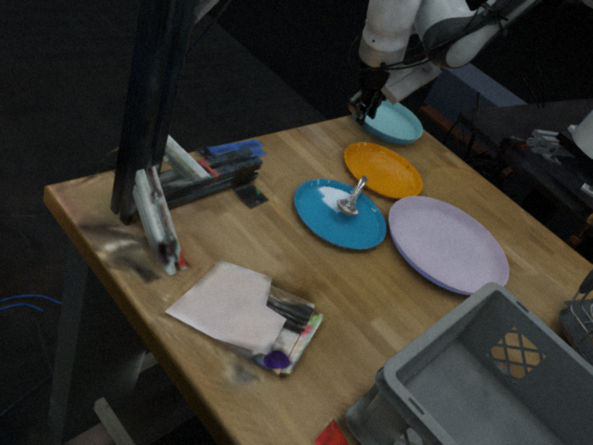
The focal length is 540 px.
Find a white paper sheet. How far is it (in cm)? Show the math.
Pixel: (221, 300)
Endpoints: (190, 289), (284, 322)
Size in the image = √((284 - 190)² + (322 - 289)²) = 100 px
Physical size ≈ 13.4 cm
Distance from the camera = focal length × physical size / size in the image = 540 × 13.4 / 100 = 72.4 cm
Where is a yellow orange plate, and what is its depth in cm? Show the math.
Pixel: (373, 160)
Endpoints: (344, 151), (421, 190)
Size in the image = √((421 - 344)² + (190 - 151)²) = 86 px
Physical size ≈ 17.8 cm
Distance from the camera = focal length × physical size / size in the image = 540 × 17.8 / 86 = 111.8 cm
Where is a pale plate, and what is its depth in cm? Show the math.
Pixel: (432, 233)
Endpoints: (390, 208), (504, 284)
Size in the image = √((504 - 390)² + (284 - 208)²) = 137 px
Physical size ≈ 24.5 cm
Distance from the camera = focal length × physical size / size in the image = 540 × 24.5 / 137 = 96.6 cm
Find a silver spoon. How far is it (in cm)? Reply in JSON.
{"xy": [344, 206], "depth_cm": 98.4}
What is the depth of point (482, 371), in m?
0.817
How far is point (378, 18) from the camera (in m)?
0.958
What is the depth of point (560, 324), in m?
0.928
